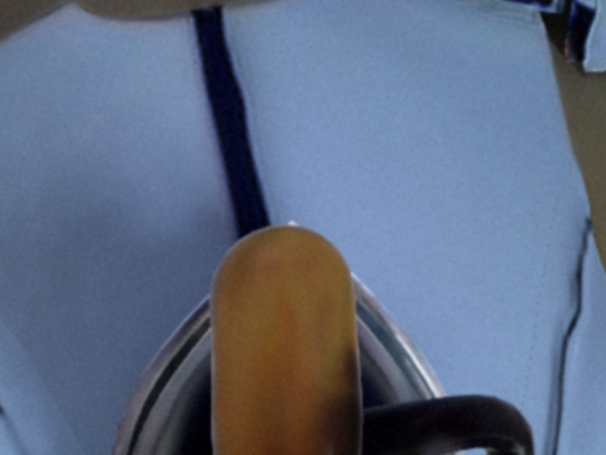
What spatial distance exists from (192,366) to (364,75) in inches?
7.36

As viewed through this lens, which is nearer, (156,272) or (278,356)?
(278,356)

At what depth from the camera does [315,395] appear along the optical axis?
0.092 meters

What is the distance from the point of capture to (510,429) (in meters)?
0.115

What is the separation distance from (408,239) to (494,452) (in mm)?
149

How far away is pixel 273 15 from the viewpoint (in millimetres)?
287

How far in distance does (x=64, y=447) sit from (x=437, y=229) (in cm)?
22.5

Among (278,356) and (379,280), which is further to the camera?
(379,280)

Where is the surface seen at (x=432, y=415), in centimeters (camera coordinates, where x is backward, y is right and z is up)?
(-11.6, 3.2, -4.5)

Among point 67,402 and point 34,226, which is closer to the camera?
point 67,402

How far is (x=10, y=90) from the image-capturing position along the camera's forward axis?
27.1cm

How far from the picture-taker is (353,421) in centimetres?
9.4

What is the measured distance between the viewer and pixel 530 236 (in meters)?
0.262

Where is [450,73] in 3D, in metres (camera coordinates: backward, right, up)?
(-0.282, 0.086, 0.091)

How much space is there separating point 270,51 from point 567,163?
18.4 centimetres

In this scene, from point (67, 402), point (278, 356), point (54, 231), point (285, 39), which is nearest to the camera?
point (278, 356)

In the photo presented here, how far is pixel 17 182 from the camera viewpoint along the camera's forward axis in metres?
0.257

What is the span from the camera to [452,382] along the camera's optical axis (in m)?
0.242

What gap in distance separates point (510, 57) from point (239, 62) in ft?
0.537

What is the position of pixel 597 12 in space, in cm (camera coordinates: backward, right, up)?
(-26.6, 18.3, 14.0)

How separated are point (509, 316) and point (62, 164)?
255 millimetres

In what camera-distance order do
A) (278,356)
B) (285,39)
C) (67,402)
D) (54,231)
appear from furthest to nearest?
1. (285,39)
2. (54,231)
3. (67,402)
4. (278,356)

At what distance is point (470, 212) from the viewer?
0.863ft
